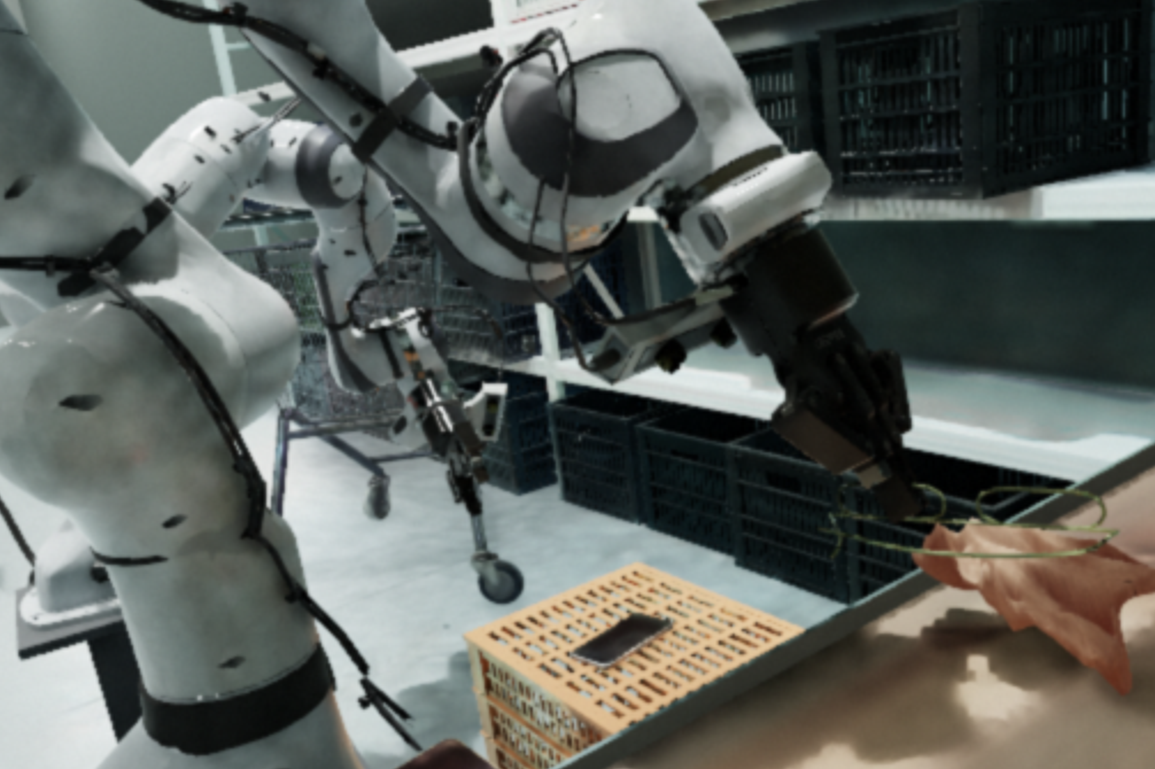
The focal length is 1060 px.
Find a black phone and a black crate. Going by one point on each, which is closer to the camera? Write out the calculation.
Black phone: pixel (632, 641), depth ≈ 146.2 cm
Black crate: pixel (1103, 143), depth ≈ 175.5 cm
Compare the depths: 146.2 < 175.5
Closer: black phone
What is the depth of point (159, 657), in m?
0.65
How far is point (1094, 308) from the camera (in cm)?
212.2
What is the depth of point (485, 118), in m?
0.60
